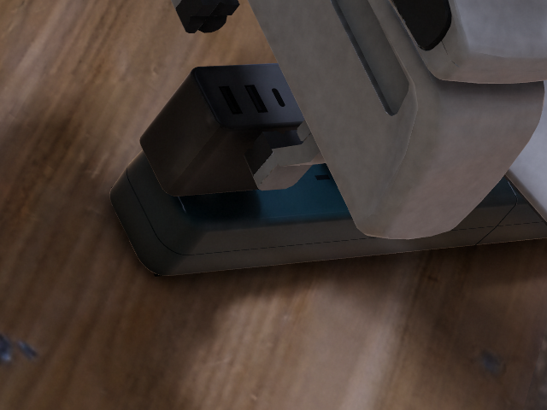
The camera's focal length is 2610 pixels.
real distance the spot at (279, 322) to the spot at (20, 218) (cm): 11.5
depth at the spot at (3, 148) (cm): 100.6
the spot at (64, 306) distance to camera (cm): 97.3
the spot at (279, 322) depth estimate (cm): 103.2
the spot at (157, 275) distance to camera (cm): 100.9
